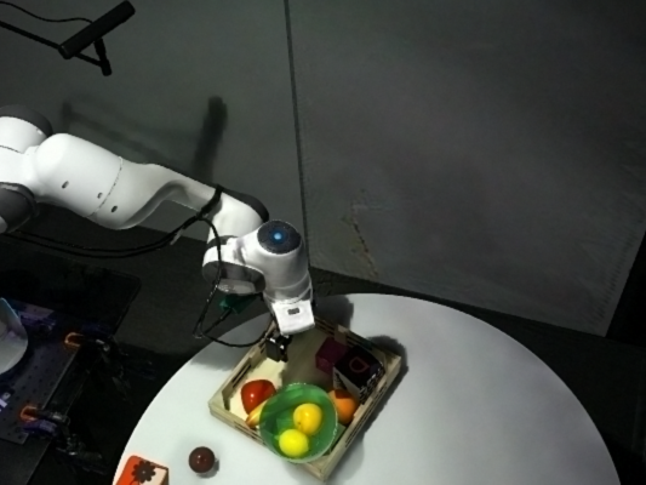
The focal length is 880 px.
What's the depth of the dark red fruit at (199,463) in this frame?
About 1.72 metres.
What's the depth of the yellow orange fruit at (308,421) in this frame?
About 1.69 metres.
What's the depth of the spot at (464,454) in this frame?
About 1.76 metres.
What's the depth of the spot at (188,234) in this frame?
About 3.05 metres.
